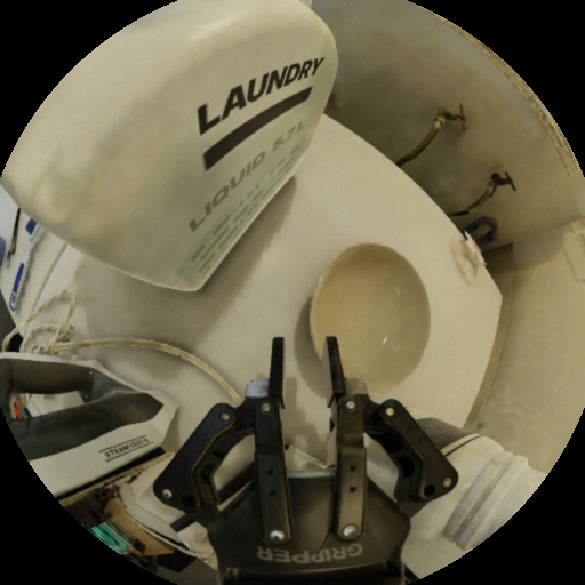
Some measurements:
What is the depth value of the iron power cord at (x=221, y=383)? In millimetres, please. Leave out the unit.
181
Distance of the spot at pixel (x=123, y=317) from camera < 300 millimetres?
yes
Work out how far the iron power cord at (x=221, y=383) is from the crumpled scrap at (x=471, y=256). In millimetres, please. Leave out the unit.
419
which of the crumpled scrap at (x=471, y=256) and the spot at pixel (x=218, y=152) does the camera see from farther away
crumpled scrap at (x=471, y=256)
